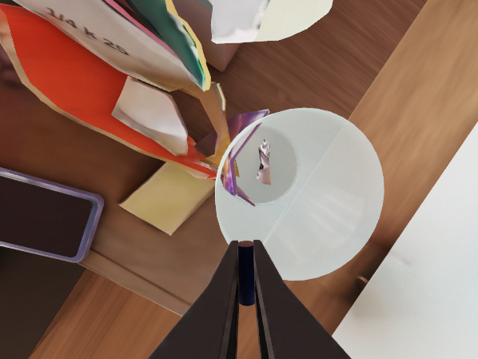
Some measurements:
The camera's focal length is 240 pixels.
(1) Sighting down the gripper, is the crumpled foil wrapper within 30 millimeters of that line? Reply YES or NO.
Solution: NO
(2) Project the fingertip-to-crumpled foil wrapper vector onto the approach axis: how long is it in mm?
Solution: 169 millimeters
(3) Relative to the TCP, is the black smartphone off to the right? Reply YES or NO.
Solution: NO
